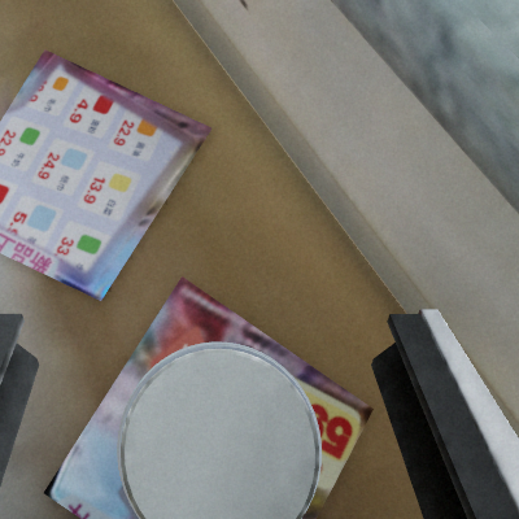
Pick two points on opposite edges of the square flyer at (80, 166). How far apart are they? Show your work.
Actual size ~ 14.0 cm
Edge pixels: (21, 263), (128, 88)
Apparent size = sqrt((128 - 21)**2 + (263 - 88)**2) = 205 px
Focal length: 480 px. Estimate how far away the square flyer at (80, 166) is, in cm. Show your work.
Depth = focal length * actual size / apparent size = 480 * 14.0 / 205 = 32.8 cm
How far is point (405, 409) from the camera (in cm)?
11.2
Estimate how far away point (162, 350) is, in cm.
27.3
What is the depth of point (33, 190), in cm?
30.8
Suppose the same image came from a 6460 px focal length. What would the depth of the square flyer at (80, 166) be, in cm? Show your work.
Depth = focal length * actual size / apparent size = 6460 * 14.0 / 205 = 441.2 cm
